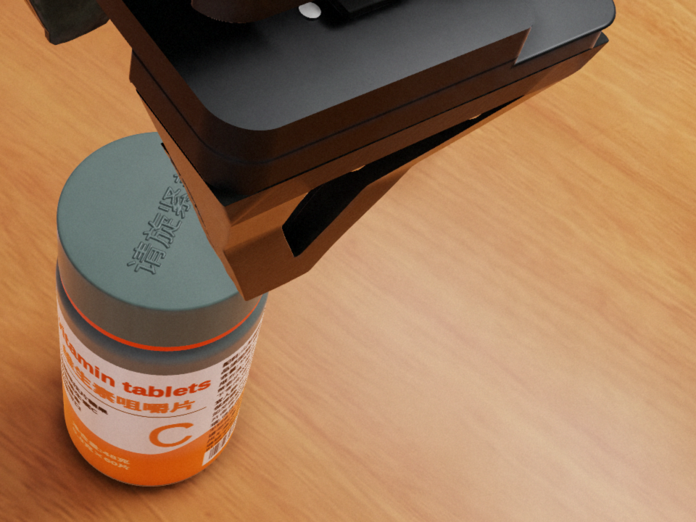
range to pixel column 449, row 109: 0.137 meters.
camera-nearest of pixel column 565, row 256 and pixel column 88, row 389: Pixel column 88, row 389.
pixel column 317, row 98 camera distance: 0.117 meters.
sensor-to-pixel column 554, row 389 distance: 0.362 meters.
